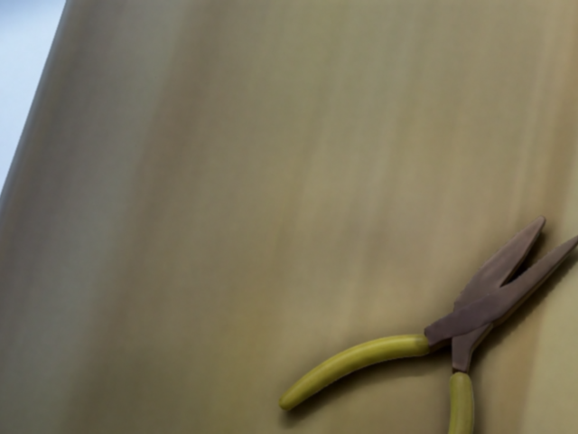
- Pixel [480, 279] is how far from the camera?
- 645 mm
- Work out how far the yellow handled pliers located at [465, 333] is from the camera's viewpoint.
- 636 mm
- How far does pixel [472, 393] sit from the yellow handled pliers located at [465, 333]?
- 22 mm
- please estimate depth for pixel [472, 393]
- 629 mm
